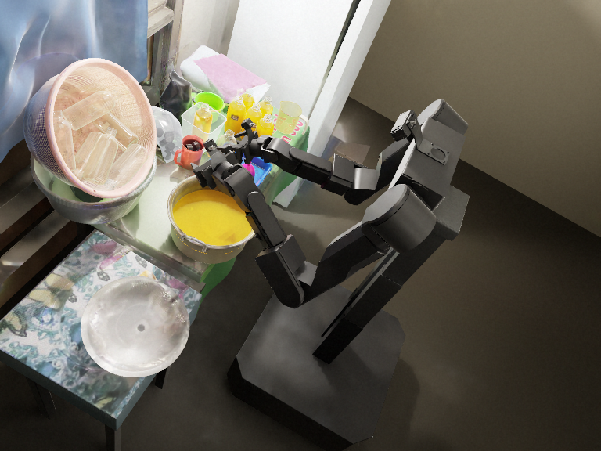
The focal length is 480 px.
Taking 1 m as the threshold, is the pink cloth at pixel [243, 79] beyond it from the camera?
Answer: Yes.
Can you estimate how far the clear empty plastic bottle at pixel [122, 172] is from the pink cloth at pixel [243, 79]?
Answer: 0.76 m.
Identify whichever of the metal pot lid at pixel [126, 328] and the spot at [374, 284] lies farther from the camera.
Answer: The spot at [374, 284].
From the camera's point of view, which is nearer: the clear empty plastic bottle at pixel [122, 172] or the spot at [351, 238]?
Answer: The spot at [351, 238].
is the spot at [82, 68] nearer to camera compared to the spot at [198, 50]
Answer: Yes.
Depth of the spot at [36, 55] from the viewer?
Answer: 1.17 m.
